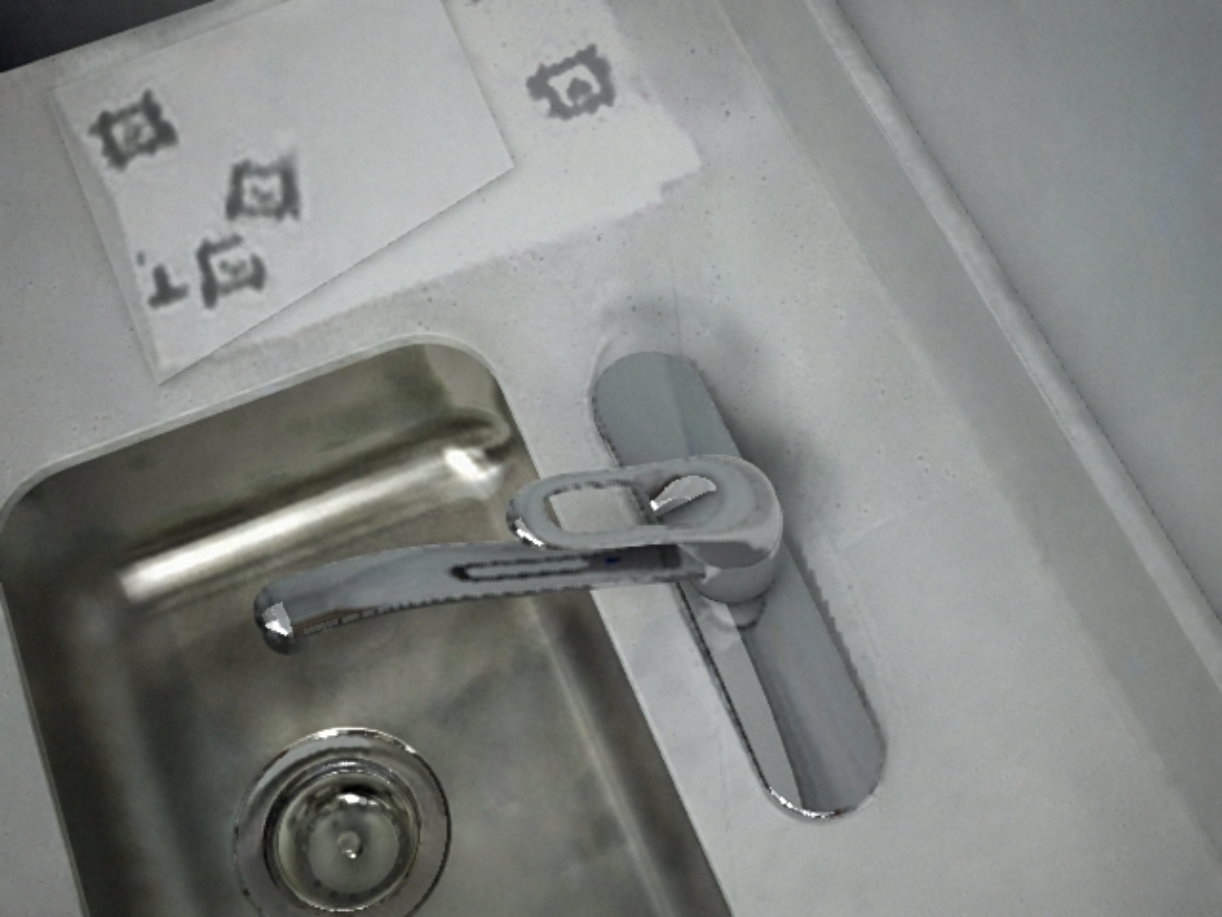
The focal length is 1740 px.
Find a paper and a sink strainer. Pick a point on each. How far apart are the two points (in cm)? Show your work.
Paper: at (298, 128), depth ≈ 96.5 cm
Sink strainer: at (358, 809), depth ≈ 97.1 cm
Difference across the image ≈ 37.9 cm
Depth difference = 97.1 − 96.5 = 0.6 cm
Straight-line distance = √(difference across the image² + depth difference²) = √(37.9² + 0.6²) = 37.9 cm
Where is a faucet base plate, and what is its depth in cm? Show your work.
Pixel: (808, 738)
Edges: (746, 601), (845, 817)
Span in the image = √((845 − 746)² + (817 − 601)²) = 238 px
True span ≈ 10.7 cm
Depth = focal length × true span ÷ span in the image = 1740 × 10.7 ÷ 238 = 78.2 cm
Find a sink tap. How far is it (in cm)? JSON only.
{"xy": [411, 583], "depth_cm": 69.2}
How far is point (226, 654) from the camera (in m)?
0.984
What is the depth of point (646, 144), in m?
0.953
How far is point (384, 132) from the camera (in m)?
0.961
